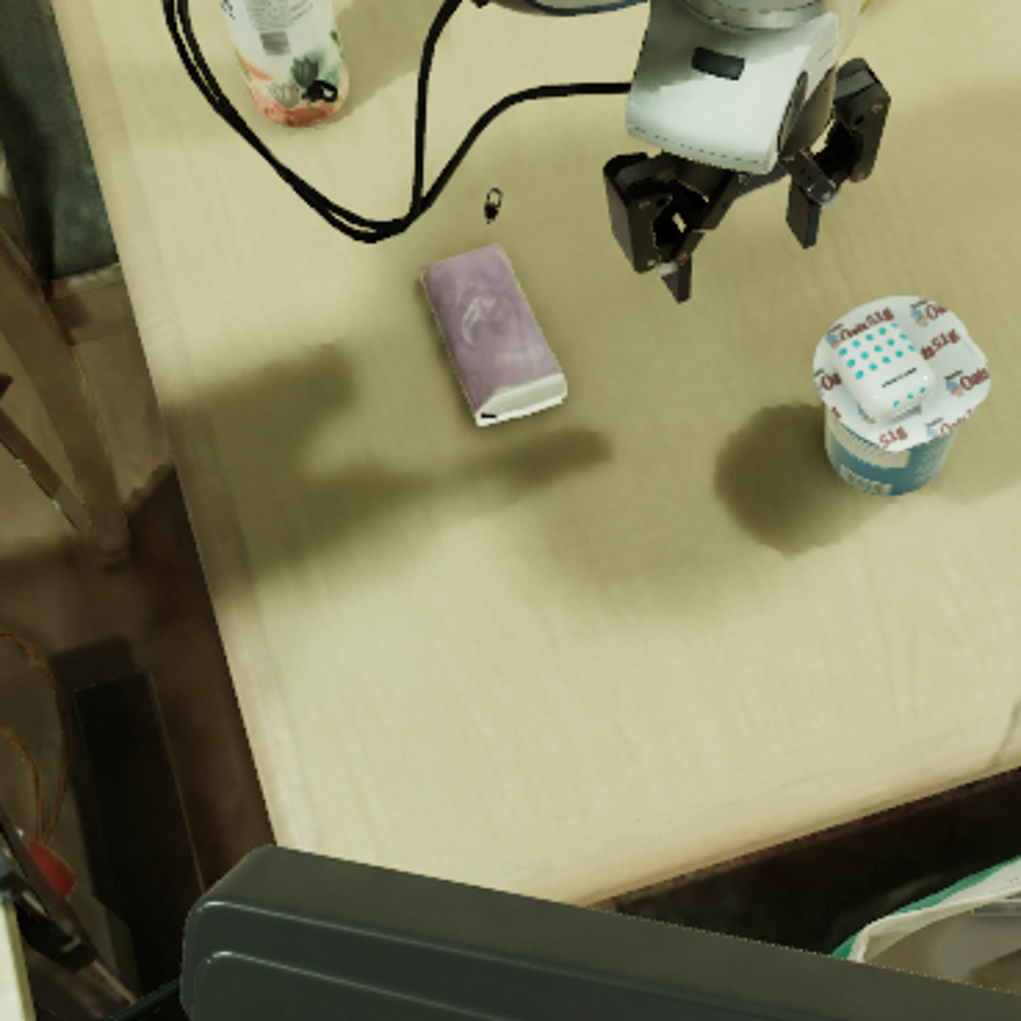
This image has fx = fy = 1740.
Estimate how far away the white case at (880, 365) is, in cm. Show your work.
Real size ≈ 5.1 cm
Edges: (857, 334), (910, 407)
Size in pixels = sqrt((910 - 857)^2 + (407 - 334)^2) = 90 px
Distance = focal length * real size / size in pixels = 1740 * 5.1 / 90 = 98.6 cm
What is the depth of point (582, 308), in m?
1.089
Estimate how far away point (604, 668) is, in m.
1.001
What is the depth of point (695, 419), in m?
1.061
